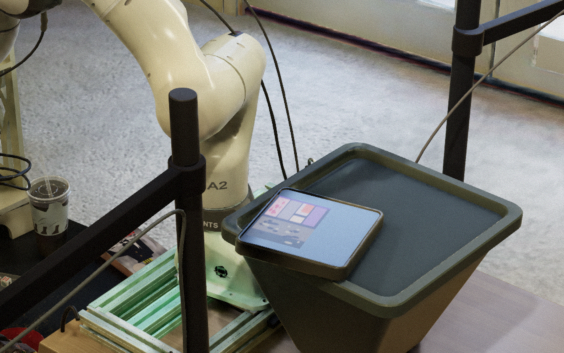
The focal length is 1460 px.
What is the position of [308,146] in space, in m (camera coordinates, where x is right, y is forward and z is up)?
(0.075, 4.153, 0.084)

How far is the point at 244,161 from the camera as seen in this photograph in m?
2.326

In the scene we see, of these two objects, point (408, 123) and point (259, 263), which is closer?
point (259, 263)

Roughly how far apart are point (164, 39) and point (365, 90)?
2256mm

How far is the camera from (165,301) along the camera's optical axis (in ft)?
7.777

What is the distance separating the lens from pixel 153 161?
4.080m

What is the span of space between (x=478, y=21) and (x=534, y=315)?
498mm

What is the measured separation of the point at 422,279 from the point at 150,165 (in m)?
2.085

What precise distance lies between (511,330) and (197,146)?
0.757 meters

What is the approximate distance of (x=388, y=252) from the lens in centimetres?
214.5

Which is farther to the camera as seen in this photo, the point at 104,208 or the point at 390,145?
the point at 390,145

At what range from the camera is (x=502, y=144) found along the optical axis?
13.689ft

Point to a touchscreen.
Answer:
[307,246]

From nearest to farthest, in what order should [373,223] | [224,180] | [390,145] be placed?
[373,223]
[224,180]
[390,145]

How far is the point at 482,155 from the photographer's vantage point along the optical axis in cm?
412.3

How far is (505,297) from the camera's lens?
2.457 m

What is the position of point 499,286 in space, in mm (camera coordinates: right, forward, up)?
(371, 2482, -187)

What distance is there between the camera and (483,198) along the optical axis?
7.391 ft
